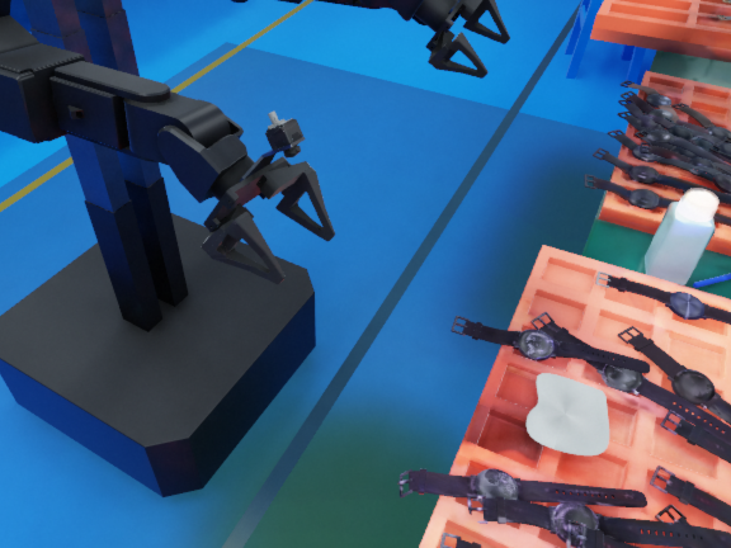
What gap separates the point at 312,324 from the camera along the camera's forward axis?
1.614 metres

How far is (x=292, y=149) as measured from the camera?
0.604m

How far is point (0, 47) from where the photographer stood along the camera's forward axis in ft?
2.399

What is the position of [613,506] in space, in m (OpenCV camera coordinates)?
(0.244, 0.230, 0.636)

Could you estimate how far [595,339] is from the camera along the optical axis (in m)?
0.795

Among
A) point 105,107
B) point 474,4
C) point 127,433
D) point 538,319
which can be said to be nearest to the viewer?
point 105,107

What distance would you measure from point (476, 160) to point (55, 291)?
1.612m

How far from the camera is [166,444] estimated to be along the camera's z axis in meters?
1.227

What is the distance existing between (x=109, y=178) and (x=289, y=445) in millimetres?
766

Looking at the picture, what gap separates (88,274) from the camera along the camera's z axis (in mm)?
1555

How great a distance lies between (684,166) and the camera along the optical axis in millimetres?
1070

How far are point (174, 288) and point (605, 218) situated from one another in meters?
0.950

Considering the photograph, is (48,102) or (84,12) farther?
(84,12)

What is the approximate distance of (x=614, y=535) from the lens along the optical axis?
2.001 ft

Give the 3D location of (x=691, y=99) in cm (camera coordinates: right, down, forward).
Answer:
(62.9, -33.9, 126.3)

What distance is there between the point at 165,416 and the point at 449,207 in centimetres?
131.8

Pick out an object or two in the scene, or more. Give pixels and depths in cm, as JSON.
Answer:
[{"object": "black watch", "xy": [674, 300], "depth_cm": 83.8}]

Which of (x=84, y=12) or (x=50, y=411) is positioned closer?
(x=84, y=12)
